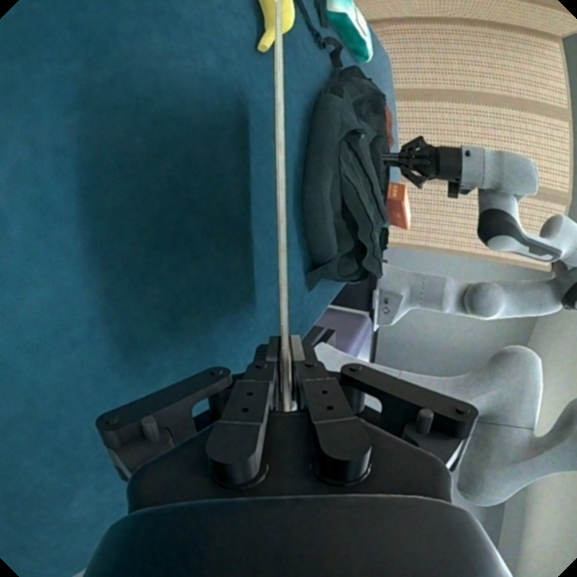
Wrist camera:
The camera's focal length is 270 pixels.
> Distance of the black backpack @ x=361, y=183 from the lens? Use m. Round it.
0.41
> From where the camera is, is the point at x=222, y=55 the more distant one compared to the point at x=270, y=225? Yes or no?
No
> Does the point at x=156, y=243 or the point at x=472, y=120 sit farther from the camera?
point at x=472, y=120
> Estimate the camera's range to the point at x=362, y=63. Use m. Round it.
0.49
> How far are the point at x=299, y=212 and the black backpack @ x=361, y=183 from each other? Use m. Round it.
0.15
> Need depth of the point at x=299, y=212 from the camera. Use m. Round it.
0.33
